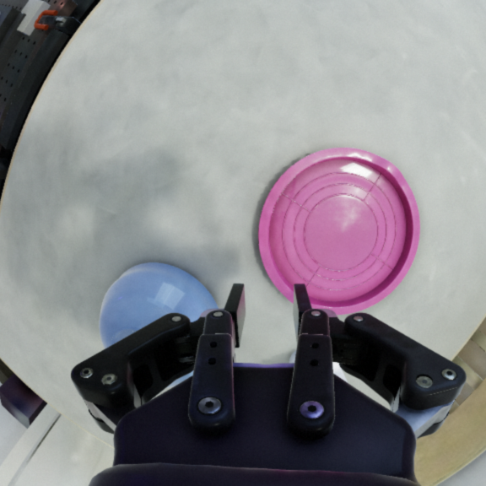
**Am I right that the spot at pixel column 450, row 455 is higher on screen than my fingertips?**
no

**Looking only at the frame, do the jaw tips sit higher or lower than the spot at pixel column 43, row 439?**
higher

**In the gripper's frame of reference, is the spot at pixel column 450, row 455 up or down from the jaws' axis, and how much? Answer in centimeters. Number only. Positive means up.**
-33

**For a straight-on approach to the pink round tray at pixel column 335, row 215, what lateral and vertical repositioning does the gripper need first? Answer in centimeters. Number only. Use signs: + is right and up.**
7, 4

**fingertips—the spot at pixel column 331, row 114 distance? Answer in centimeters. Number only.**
20

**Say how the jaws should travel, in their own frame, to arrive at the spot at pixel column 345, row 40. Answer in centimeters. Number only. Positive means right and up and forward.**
8, 24, 12

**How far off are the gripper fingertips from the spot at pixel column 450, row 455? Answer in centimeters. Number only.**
44

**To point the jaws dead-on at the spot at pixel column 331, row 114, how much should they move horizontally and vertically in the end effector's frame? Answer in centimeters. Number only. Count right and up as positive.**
6, 14

